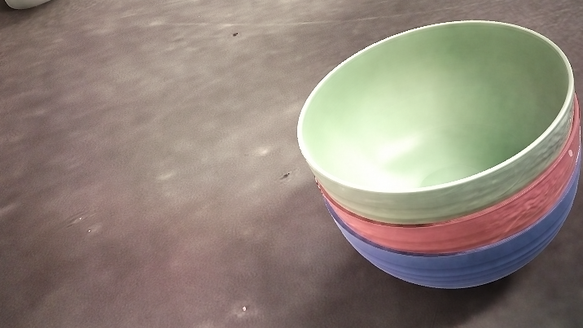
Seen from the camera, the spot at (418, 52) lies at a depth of 45 centimetres.
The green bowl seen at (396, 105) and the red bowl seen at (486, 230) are 13 centimetres apart.
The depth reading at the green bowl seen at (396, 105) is 46 centimetres.
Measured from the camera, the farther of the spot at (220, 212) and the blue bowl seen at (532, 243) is the spot at (220, 212).
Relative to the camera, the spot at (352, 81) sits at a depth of 45 centimetres.
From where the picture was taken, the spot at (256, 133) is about 60 centimetres away.
